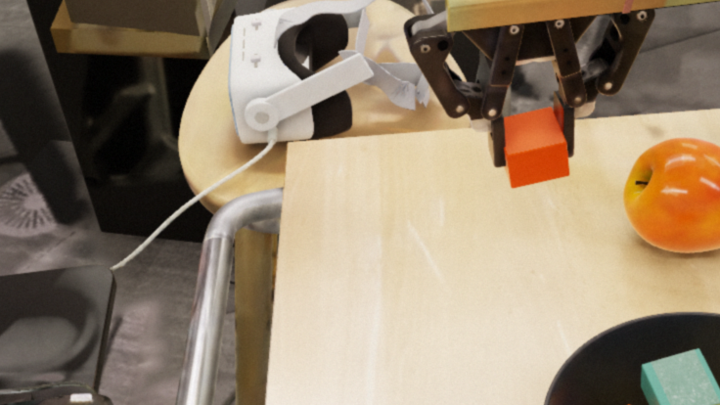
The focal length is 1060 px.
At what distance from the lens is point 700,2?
48.2 cm

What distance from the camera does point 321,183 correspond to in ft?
2.696

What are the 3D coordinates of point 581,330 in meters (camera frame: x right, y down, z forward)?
(0.142, 0.081, 0.678)

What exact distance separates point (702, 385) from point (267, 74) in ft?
1.894

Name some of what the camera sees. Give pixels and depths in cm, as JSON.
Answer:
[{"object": "red block", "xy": [532, 145], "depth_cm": 62.4}, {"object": "teal block", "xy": [681, 397], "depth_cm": 54.9}, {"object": "white vr headset", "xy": [275, 76], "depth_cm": 101.2}, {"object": "red apple", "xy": [684, 207], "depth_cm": 67.4}]

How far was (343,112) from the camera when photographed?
1031mm

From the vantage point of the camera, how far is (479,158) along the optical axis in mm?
827

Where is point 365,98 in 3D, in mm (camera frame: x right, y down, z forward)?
(6, -111, 1119)

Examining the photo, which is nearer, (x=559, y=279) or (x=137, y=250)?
(x=559, y=279)

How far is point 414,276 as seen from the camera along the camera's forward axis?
0.731 m

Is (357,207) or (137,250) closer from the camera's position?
(357,207)

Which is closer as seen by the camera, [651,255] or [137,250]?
[651,255]

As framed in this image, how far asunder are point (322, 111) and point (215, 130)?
13.5 cm

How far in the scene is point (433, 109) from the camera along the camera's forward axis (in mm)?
1092

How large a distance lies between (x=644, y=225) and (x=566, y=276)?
0.204 ft

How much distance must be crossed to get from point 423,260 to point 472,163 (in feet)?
0.380

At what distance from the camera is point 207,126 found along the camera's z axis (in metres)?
1.107

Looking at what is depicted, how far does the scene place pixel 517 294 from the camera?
708mm
